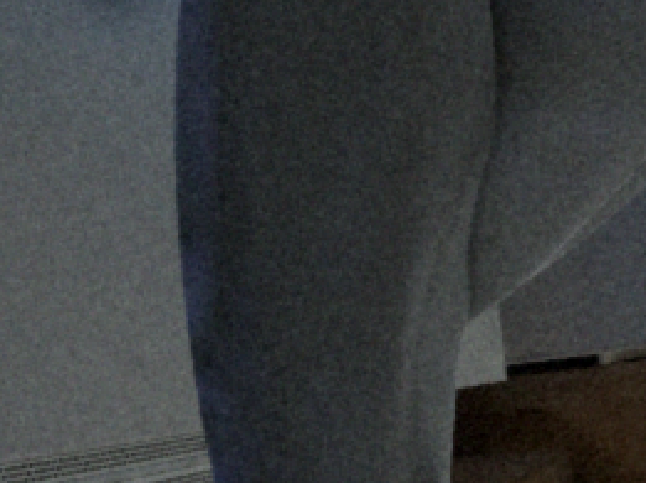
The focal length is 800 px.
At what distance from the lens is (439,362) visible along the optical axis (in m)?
0.09

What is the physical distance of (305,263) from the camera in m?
0.03

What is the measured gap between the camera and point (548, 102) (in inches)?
3.53

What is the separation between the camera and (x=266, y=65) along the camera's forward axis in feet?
0.10

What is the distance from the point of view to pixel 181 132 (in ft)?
0.10

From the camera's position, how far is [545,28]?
0.09 metres

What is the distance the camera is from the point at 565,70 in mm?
88

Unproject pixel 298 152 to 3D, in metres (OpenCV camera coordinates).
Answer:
(-0.001, -0.004, 0.032)

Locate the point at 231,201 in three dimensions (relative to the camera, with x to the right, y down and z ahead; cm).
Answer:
(-0.3, -0.1, 2.9)

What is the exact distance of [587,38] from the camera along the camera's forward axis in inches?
3.47

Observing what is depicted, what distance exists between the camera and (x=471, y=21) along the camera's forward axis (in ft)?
0.21
